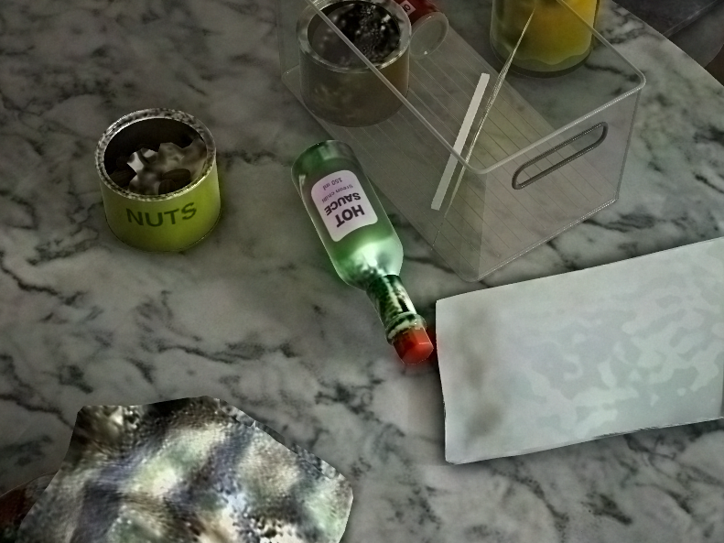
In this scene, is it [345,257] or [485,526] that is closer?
[485,526]

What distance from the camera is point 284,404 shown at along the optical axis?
1109 millimetres

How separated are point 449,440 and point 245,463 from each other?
0.13 meters

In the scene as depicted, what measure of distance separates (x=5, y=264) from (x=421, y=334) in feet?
1.00

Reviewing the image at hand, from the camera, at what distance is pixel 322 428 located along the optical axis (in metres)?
1.10

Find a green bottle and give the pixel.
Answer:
[355, 255]

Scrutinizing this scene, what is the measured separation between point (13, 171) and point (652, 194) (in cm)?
46.9

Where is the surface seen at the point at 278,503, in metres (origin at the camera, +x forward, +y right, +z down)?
(1.038, -0.052, 0.144)

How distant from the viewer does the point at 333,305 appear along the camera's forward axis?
115.7cm

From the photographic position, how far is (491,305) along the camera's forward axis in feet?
3.74

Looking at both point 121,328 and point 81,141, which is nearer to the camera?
point 121,328

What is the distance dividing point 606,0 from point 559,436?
42.6 centimetres

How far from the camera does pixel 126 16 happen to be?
1.33m

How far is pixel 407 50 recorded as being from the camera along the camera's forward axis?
1.23 meters

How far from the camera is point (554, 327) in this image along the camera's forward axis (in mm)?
1126

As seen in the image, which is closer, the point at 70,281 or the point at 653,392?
the point at 653,392

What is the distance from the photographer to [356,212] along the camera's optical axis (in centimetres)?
114.4

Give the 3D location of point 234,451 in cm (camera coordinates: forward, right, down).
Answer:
(105.5, -8.0, 11.4)
